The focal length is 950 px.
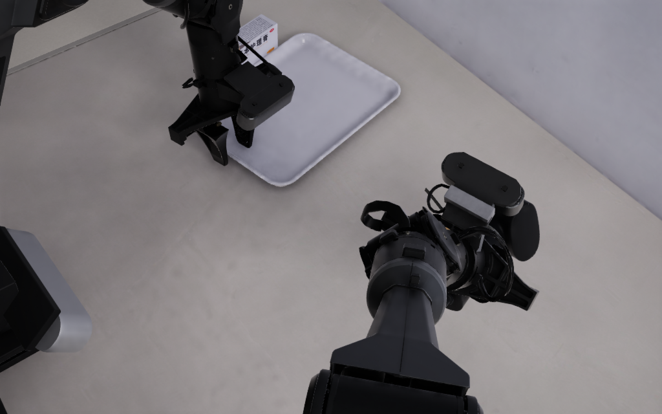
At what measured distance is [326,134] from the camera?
4.180 ft

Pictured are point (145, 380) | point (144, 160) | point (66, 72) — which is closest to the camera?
point (145, 380)

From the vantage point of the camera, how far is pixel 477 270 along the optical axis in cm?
86.5

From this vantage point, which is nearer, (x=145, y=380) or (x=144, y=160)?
(x=145, y=380)

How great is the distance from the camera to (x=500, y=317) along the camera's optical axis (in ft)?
3.60

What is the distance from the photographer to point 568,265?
1.15 m

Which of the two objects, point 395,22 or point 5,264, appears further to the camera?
point 395,22

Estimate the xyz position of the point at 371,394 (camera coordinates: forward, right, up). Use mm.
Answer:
(516, 22, -102)

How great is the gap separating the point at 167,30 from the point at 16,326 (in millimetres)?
955

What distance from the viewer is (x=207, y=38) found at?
1.07 meters

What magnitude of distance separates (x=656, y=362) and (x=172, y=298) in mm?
552

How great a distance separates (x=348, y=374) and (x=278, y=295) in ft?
1.83

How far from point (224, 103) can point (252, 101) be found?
6.1 cm

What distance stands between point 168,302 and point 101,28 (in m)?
0.51

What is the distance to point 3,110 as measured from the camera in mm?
1289

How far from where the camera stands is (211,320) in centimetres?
108.0

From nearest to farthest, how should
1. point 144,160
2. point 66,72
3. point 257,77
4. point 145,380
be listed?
point 145,380
point 257,77
point 144,160
point 66,72

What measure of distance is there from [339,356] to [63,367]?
580 millimetres

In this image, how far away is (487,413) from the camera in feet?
3.33

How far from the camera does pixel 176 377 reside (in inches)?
40.59

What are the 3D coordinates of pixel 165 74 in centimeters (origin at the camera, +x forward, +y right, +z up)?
(134.9, -23.5, 18.8)

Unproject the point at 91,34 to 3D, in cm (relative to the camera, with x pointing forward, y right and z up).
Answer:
(139.8, -35.2, 25.3)

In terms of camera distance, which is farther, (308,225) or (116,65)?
(116,65)
